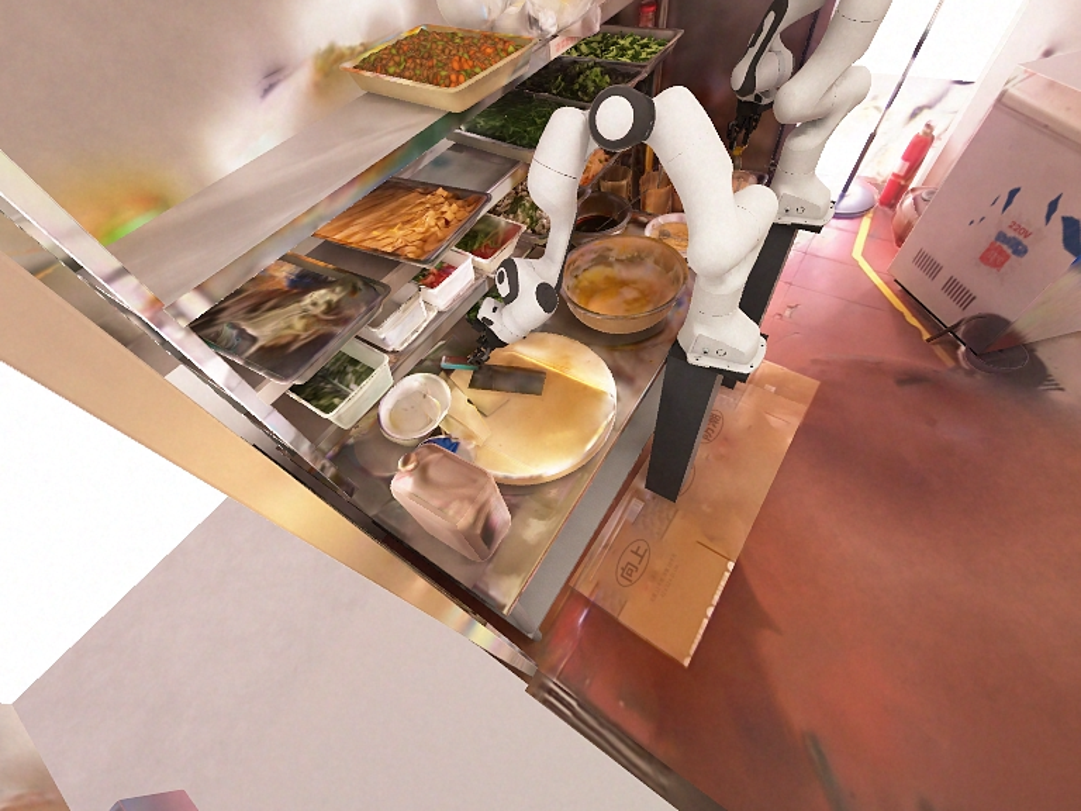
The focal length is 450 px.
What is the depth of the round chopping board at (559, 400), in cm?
124.0
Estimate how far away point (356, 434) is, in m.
1.306
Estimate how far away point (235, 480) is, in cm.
30.3
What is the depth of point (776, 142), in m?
1.664
